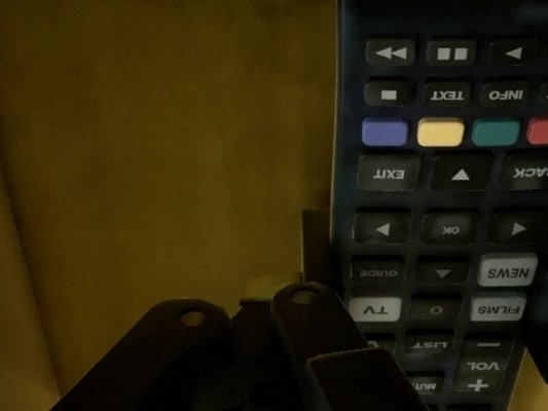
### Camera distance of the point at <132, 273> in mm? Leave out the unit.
188

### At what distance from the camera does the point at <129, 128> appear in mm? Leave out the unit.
166

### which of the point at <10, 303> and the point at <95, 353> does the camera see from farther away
point at <95, 353>

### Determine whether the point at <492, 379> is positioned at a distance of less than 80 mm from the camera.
Nope

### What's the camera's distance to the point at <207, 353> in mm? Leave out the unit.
112

